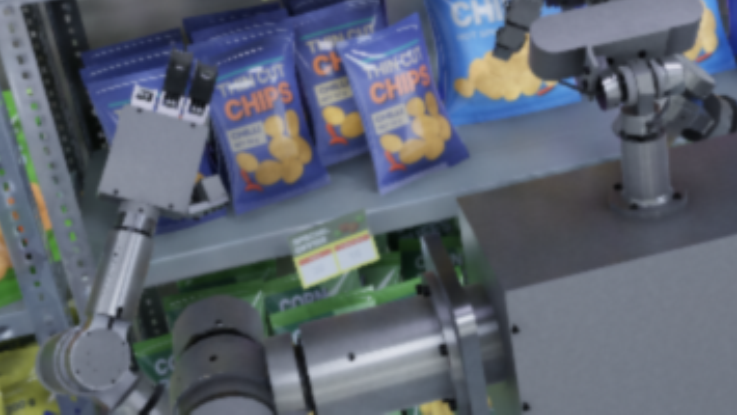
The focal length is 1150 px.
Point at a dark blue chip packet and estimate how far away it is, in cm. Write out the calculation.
Pixel: (391, 113)
Endpoints: (373, 33), (425, 176)
Size in the image = √((425 − 373)² + (176 − 33)²) = 152 px
Actual size ≈ 19.7 cm
Depth = focal length × actual size ÷ size in the image = 1150 × 19.7 ÷ 152 = 149.0 cm
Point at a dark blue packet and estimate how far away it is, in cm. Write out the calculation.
Pixel: (243, 94)
Endpoints: (239, 45), (284, 200)
Size in the image = √((284 − 239)² + (200 − 45)²) = 161 px
Actual size ≈ 20.6 cm
Depth = focal length × actual size ÷ size in the image = 1150 × 20.6 ÷ 161 = 147.1 cm
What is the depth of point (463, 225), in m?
1.058
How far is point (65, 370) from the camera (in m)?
1.154
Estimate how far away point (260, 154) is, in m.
1.444
